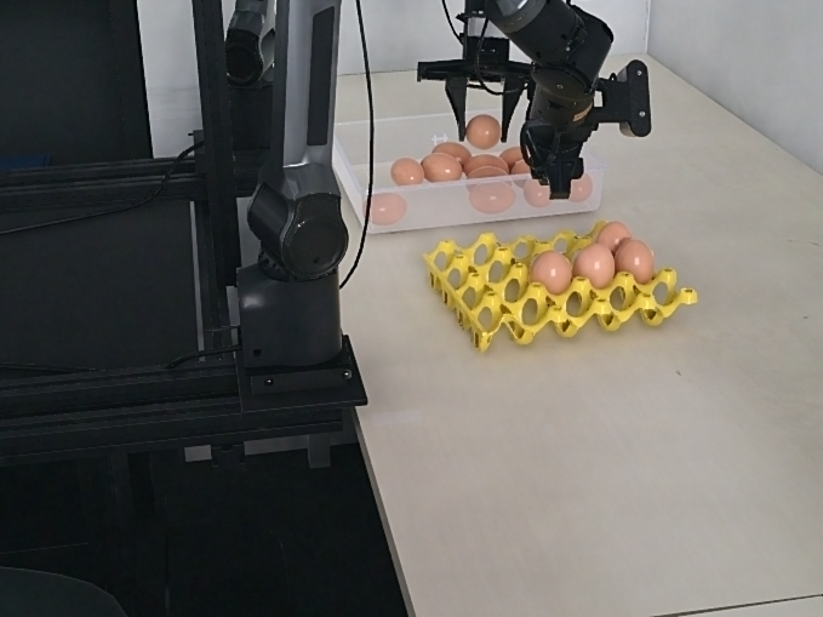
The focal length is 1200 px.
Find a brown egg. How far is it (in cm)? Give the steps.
Position in the image: (481, 135)
Edge pixels: (465, 132), (501, 132)
Span in the image = 501 - 465 = 36 px
True span: about 4.2 cm
Depth = focal length * true span / span in the image = 1200 * 4.2 / 36 = 140.0 cm
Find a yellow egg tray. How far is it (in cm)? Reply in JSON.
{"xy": [645, 302], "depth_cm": 117.1}
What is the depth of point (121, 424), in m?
1.05
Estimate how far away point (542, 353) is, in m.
1.17
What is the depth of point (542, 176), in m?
1.24
